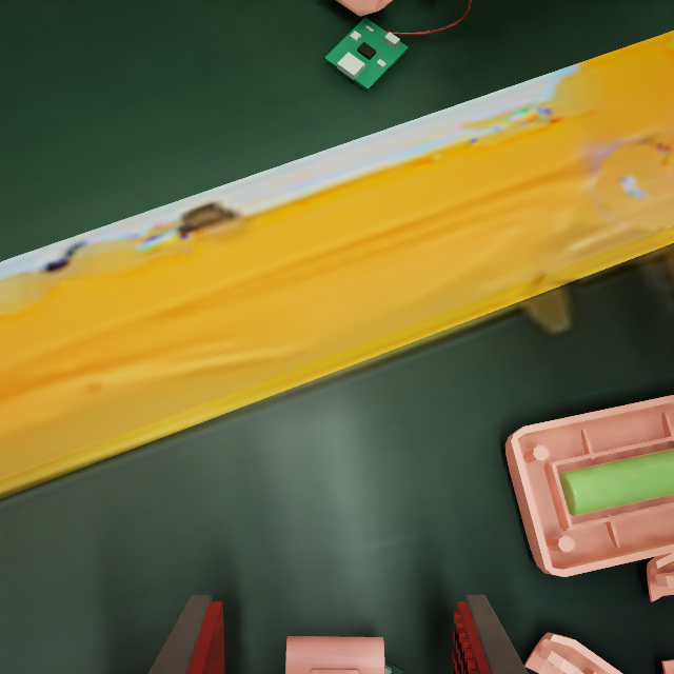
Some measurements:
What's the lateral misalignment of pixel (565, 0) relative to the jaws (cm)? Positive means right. 8.9
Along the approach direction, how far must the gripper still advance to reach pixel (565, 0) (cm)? 14.5
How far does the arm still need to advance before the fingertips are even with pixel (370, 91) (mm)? 126
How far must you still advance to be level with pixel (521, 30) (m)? 0.139
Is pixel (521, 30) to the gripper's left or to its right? right
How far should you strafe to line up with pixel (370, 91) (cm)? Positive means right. 1.2
